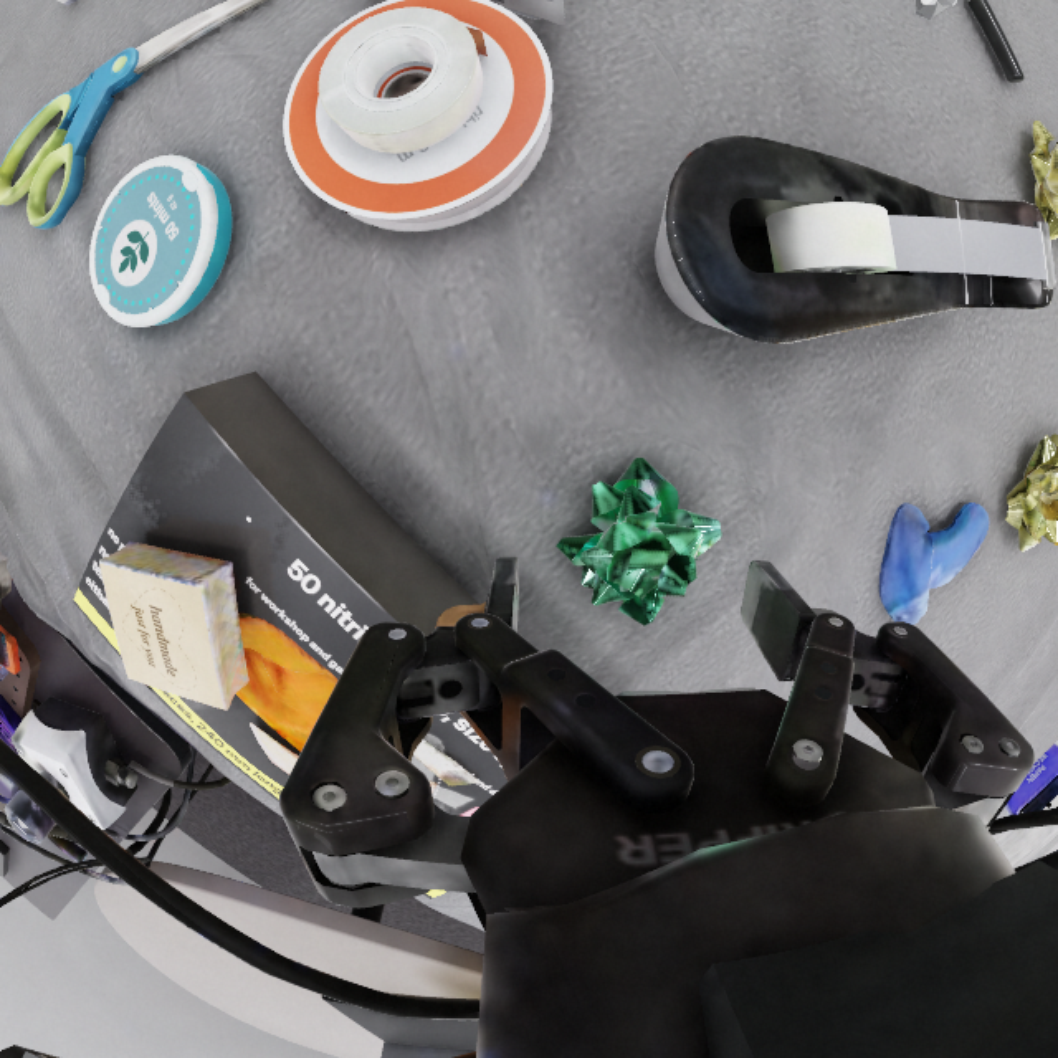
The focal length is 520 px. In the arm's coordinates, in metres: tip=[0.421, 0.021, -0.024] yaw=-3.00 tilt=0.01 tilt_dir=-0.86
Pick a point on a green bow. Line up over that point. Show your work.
Green bow: at (633, 514)
Spot straight below the gripper: (619, 537)
Error right in the picture: about 0.003 m
Error up in the picture: about 0.014 m
Picture right, in the arm's axes = (cos(yaw), sin(yaw)) = (cos(-3.00), sin(-3.00)) = (-0.990, -0.141)
Picture up, in the arm's axes = (-sin(yaw), cos(yaw)) = (0.141, -0.990)
Move = error right * picture right + error up * picture up = 0.003 * (-0.990, -0.141) + 0.014 * (0.141, -0.990) = (-0.001, -0.014) m
Target = tip + move = (0.421, 0.021) + (-0.001, -0.014) = (0.420, 0.007) m
Length of the move = sqrt((-0.001)^2 + (-0.014)^2) = 0.014 m
Already lined up (within 0.02 m)? 0.014 < 0.02, so yes
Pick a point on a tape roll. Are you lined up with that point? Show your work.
Tape roll: at (352, 73)
Spot straight below the gripper: (619, 537)
Error right in the picture: about -0.096 m
Error up in the picture: about 0.169 m
Picture right, in the arm's axes = (cos(yaw), sin(yaw)) = (cos(-3.00), sin(-3.00)) = (-0.990, -0.141)
Picture up, in the arm's axes = (-sin(yaw), cos(yaw)) = (0.141, -0.990)
Move = error right * picture right + error up * picture up = -0.096 * (-0.990, -0.141) + 0.169 * (0.141, -0.990) = (0.119, -0.154) m
Target = tip + move = (0.421, 0.021) + (0.119, -0.154) = (0.540, -0.133) m
Length of the move = sqrt(0.119^2 + (-0.154)^2) = 0.195 m
Lined up (within 0.02 m)? 0.195 >= 0.02, so no
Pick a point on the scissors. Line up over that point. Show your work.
Scissors: at (83, 141)
Spot straight below the gripper: (619, 537)
Error right in the picture: about -0.267 m
Error up in the picture: about 0.203 m
Picture right, in the arm's axes = (cos(yaw), sin(yaw)) = (cos(-3.00), sin(-3.00)) = (-0.990, -0.141)
Picture up, in the arm's axes = (-sin(yaw), cos(yaw)) = (0.141, -0.990)
Move = error right * picture right + error up * picture up = -0.267 * (-0.990, -0.141) + 0.203 * (0.141, -0.990) = (0.293, -0.163) m
Target = tip + move = (0.421, 0.021) + (0.293, -0.163) = (0.714, -0.142) m
Length of the move = sqrt(0.293^2 + (-0.163)^2) = 0.335 m
Already lined up (within 0.02 m)? 0.335 >= 0.02, so no
